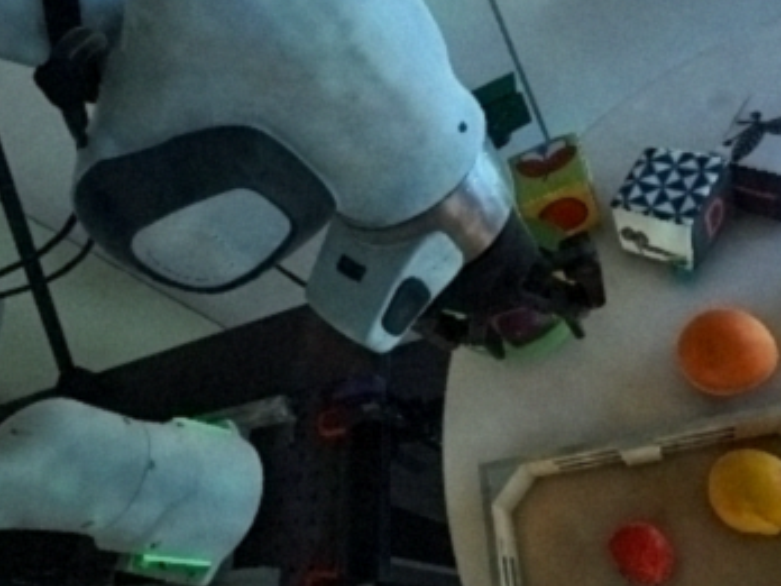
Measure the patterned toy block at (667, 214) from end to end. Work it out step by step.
Actual size ~ 10.9 cm
Opposite edges: (645, 255), (702, 155)
Size in pixels = sqrt((702 - 645)**2 + (255 - 155)**2) = 115 px
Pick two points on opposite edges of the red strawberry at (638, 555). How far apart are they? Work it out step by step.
Actual size ~ 4.2 cm
Opposite edges: (617, 566), (666, 542)
Size in pixels = sqrt((666 - 617)**2 + (566 - 542)**2) = 55 px
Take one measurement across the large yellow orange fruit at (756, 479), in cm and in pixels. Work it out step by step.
Actual size ~ 5.6 cm
Opposite edges: (756, 451), (756, 532)
Size in pixels = 532 - 451 = 81 px
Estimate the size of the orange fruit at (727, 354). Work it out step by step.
Actual size ~ 6.8 cm
Opposite edges: (706, 312), (745, 390)
Size in pixels = sqrt((745 - 706)**2 + (390 - 312)**2) = 87 px
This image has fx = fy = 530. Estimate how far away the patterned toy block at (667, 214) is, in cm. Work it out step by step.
Distance = focal length * actual size / size in pixels = 530 * 10.9 / 115 = 50.2 cm
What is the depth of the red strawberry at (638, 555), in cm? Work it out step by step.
Distance = focal length * actual size / size in pixels = 530 * 4.2 / 55 = 40.5 cm
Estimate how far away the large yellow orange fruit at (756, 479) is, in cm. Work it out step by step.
Distance = focal length * actual size / size in pixels = 530 * 5.6 / 81 = 36.6 cm
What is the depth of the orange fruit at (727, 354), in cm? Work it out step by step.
Distance = focal length * actual size / size in pixels = 530 * 6.8 / 87 = 41.4 cm
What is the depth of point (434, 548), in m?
0.856
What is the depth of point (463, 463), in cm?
55.3
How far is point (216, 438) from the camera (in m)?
0.613
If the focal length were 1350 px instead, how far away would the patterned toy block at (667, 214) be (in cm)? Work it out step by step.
Distance = focal length * actual size / size in pixels = 1350 * 10.9 / 115 = 128.0 cm
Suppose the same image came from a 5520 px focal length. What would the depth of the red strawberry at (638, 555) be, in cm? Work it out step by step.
Distance = focal length * actual size / size in pixels = 5520 * 4.2 / 55 = 421.5 cm
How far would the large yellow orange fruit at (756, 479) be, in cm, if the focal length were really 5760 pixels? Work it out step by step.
Distance = focal length * actual size / size in pixels = 5760 * 5.6 / 81 = 398.2 cm
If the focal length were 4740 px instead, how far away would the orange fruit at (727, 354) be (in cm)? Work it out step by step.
Distance = focal length * actual size / size in pixels = 4740 * 6.8 / 87 = 370.5 cm
